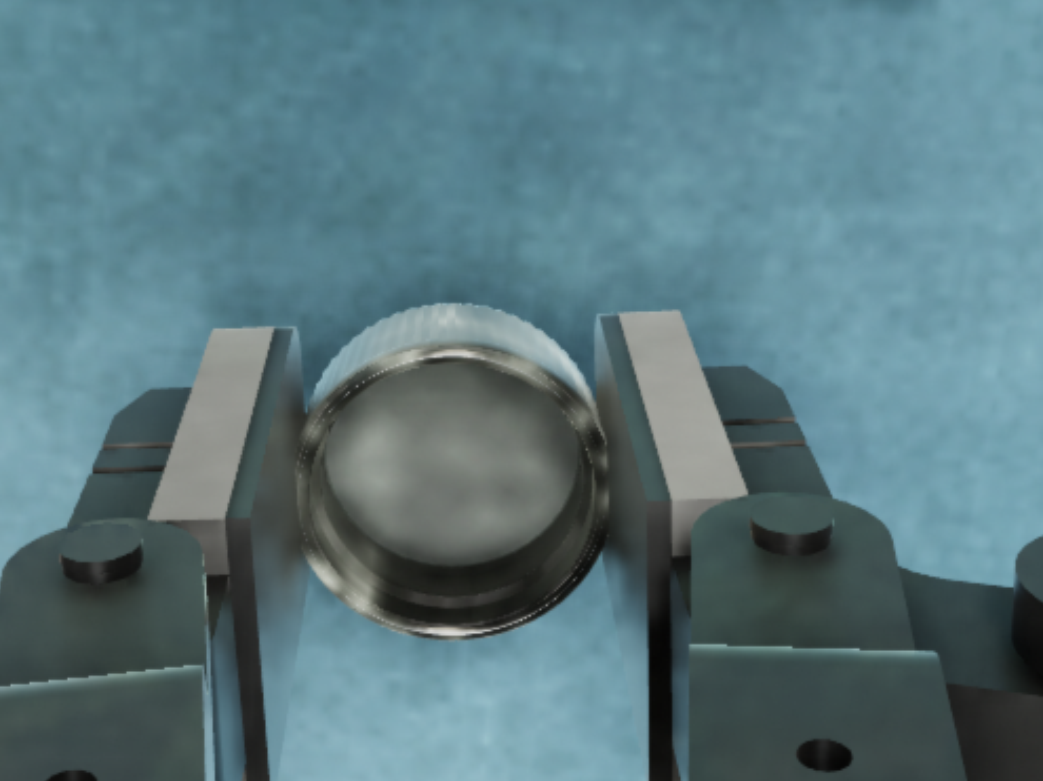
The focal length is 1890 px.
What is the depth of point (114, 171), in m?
0.174
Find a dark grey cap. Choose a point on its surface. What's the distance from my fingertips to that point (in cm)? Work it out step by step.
Where the fingertips would meet: at (450, 461), depth ≈ 15.3 cm
Dark grey cap: at (392, 474), depth ≈ 16.0 cm
Forward = object depth − fingertip depth = 16.0 − 15.3 = 0.7 cm
Right of the fingertips ≈ -0.5 cm
Down from the fingertips ≈ 0.2 cm
Distance = √(forward² + right² + down²) = √(0.7² + (-0.5)² + 0.2²) = 0.9 cm
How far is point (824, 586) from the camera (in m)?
0.108
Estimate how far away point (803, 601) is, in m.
0.107
